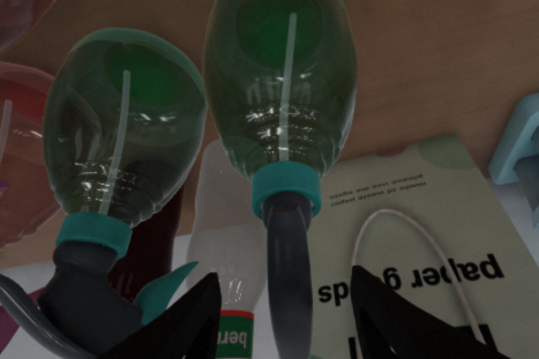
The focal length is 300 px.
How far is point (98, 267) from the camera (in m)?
0.141
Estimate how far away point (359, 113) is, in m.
0.261
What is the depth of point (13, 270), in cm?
52.3
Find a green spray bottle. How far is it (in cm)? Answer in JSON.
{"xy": [293, 96], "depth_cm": 12.2}
